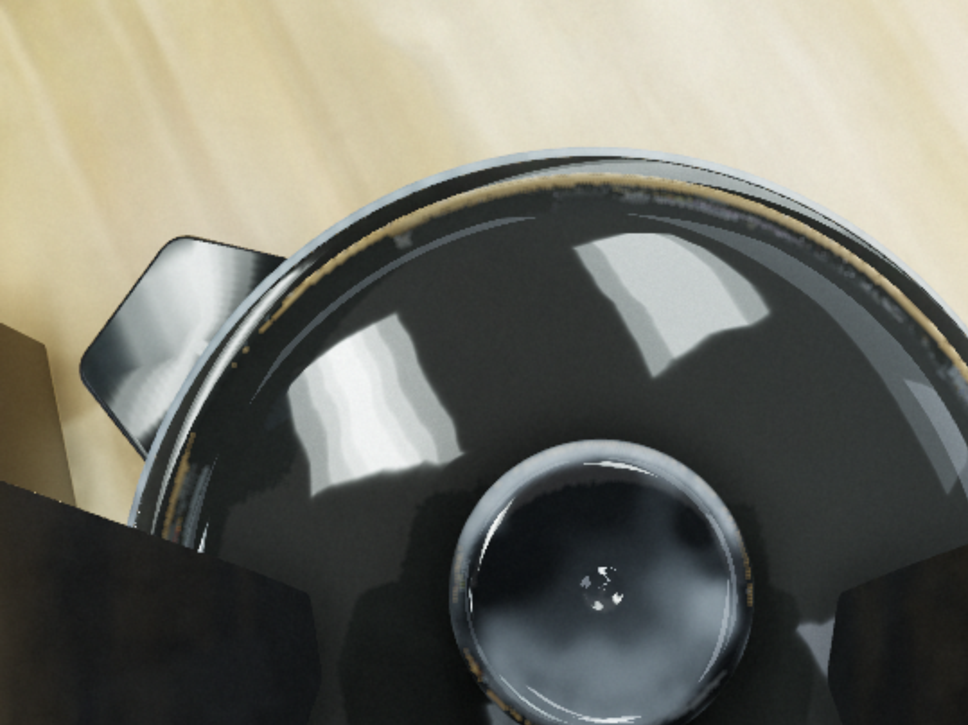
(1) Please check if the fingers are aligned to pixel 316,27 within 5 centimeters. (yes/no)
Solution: No
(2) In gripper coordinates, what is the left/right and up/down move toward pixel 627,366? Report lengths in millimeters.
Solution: 7 millimeters right, 19 millimeters up
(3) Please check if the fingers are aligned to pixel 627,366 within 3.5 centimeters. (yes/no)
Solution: Yes
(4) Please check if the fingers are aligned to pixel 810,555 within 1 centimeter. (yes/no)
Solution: No
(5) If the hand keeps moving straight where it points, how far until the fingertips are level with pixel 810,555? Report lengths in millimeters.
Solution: 14 millimeters
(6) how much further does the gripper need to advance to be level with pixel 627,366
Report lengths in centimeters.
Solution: 2.8 centimeters
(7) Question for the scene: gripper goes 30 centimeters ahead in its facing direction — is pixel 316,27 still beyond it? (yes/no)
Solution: No
